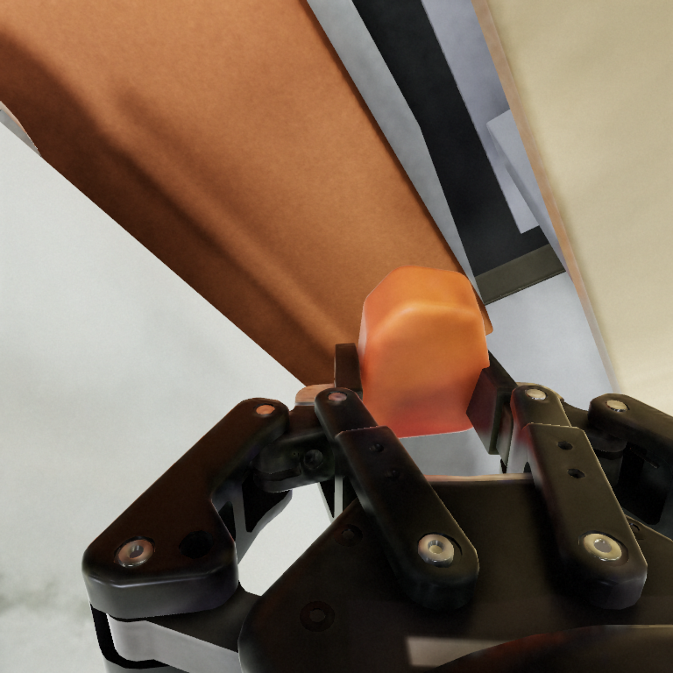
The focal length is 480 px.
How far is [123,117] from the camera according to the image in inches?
13.28

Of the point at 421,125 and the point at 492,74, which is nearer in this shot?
the point at 492,74

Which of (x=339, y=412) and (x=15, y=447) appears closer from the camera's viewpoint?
(x=339, y=412)

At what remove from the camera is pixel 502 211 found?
101.2 centimetres

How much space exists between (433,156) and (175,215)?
0.67 meters

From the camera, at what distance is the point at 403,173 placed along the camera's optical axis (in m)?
0.39

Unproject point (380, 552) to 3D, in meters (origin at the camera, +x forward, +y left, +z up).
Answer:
(0.081, -0.007, -0.036)

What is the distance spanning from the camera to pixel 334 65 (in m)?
0.32

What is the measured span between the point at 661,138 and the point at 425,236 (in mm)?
282

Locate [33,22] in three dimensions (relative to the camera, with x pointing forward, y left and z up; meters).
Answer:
(0.296, 0.185, 0.192)

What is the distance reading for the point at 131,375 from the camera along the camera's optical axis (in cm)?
22.8

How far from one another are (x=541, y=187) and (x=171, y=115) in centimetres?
27.3

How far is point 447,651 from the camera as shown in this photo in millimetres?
65

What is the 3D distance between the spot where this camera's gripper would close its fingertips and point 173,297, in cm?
16.2

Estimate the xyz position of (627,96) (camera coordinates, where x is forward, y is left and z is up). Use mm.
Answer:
(123, -74, 61)

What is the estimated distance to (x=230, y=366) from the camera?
295 millimetres

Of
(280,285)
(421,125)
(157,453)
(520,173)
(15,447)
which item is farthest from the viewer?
(421,125)

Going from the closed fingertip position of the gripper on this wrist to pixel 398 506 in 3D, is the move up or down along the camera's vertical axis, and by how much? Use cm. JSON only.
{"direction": "down", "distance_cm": 1.8}

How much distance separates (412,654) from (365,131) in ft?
1.12

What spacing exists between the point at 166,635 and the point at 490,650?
5.5 cm

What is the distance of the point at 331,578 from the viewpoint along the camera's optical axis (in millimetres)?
76

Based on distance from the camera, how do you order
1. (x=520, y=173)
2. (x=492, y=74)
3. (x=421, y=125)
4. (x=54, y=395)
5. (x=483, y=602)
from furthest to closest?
(x=421, y=125) → (x=492, y=74) → (x=520, y=173) → (x=54, y=395) → (x=483, y=602)

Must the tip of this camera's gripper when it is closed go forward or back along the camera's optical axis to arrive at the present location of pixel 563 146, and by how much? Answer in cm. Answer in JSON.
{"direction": "back", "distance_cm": 4.1}

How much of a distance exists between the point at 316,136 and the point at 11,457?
27.8 cm

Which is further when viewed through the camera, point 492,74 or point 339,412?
point 492,74

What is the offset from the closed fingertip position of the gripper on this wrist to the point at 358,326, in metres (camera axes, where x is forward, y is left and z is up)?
(0.310, 0.003, 0.020)

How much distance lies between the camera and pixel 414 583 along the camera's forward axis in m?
0.07
